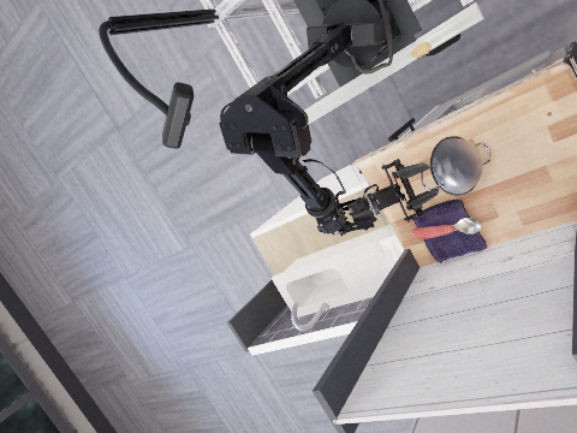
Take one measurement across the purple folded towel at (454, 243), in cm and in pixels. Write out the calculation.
Real size ≈ 10.5 cm
Edge pixels: (429, 251), (481, 236)
Size in the image = √((481 − 429)² + (251 − 236)²) = 54 px
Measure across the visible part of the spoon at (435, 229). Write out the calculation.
Real size ≈ 12.9 cm
Edge pixels: (411, 232), (479, 224)
Size in the image = √((479 − 411)² + (232 − 224)²) = 68 px
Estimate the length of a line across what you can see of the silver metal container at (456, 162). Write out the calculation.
Real size ≈ 8.8 cm
Edge pixels: (442, 190), (468, 141)
Size in the image = √((468 − 442)² + (190 − 141)²) = 55 px
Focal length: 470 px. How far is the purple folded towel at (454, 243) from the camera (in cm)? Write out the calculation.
Distance from the camera = focal length × real size / size in the image = 470 × 10.5 / 54 = 91.4 cm
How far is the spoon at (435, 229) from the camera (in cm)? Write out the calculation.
Distance from the camera = focal length × real size / size in the image = 470 × 12.9 / 68 = 89.2 cm
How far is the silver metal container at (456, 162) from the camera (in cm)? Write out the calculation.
Distance from the camera = focal length × real size / size in the image = 470 × 8.8 / 55 = 75.2 cm
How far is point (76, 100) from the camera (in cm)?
210.5
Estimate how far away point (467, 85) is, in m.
1.343
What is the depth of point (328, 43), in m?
0.630
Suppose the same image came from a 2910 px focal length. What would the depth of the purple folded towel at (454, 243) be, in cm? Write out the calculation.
Distance from the camera = focal length × real size / size in the image = 2910 × 10.5 / 54 = 565.8 cm
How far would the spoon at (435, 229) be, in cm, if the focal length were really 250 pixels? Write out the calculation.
Distance from the camera = focal length × real size / size in the image = 250 × 12.9 / 68 = 47.4 cm
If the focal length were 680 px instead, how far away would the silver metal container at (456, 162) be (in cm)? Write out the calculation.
Distance from the camera = focal length × real size / size in the image = 680 × 8.8 / 55 = 108.8 cm
